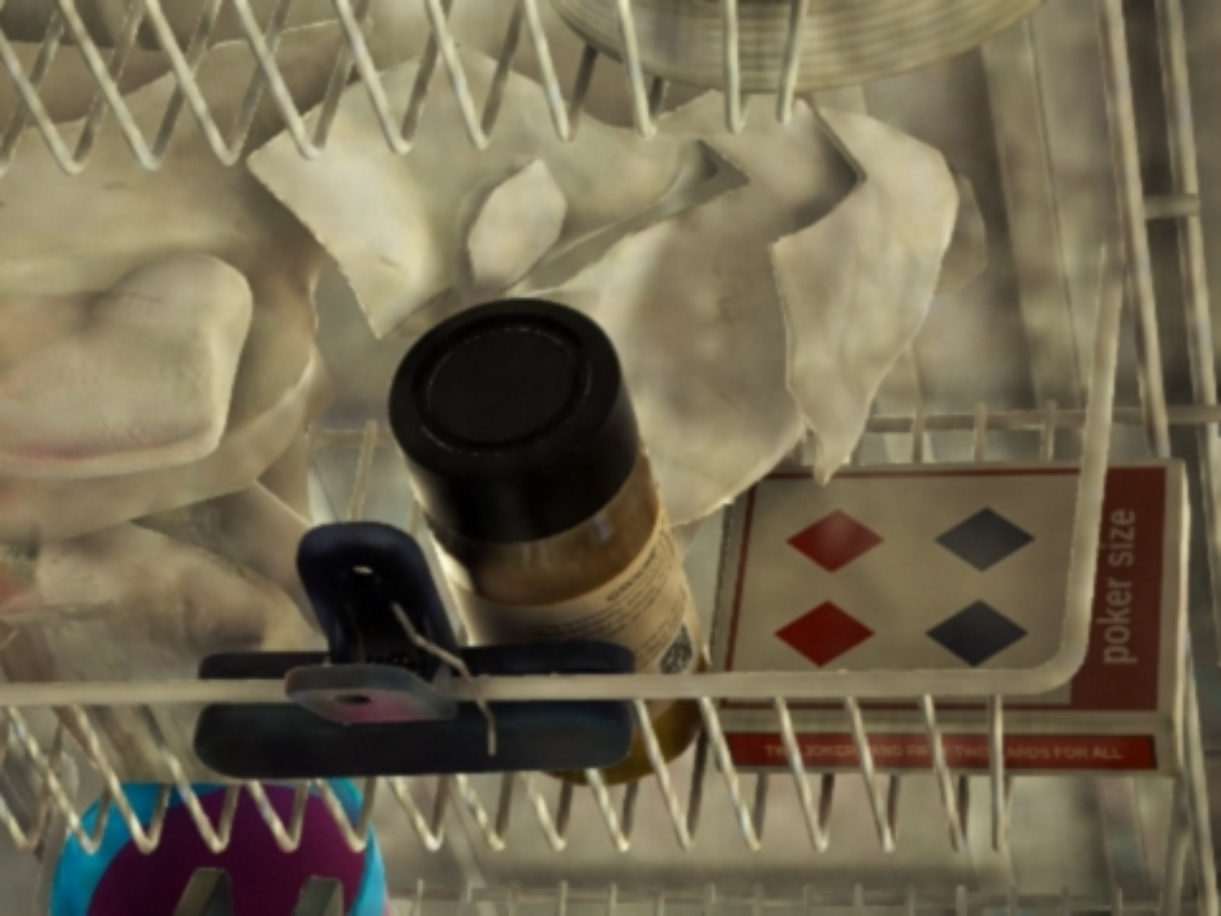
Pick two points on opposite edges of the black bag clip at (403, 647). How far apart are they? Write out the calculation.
Physical size ≈ 7.7 cm
Edge pixels: (216, 653), (615, 642)
Apparent size = √((615 − 216)² + (653 − 642)²) = 399 px
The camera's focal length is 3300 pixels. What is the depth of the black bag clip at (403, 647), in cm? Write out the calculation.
Depth = focal length × physical size ÷ apparent size = 3300 × 7.7 ÷ 399 = 63.7 cm
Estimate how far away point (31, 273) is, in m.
0.613
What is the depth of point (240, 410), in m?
0.614
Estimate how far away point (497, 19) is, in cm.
64.6
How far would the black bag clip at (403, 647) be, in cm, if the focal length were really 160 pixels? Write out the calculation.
Depth = focal length × physical size ÷ apparent size = 160 × 7.7 ÷ 399 = 3.1 cm
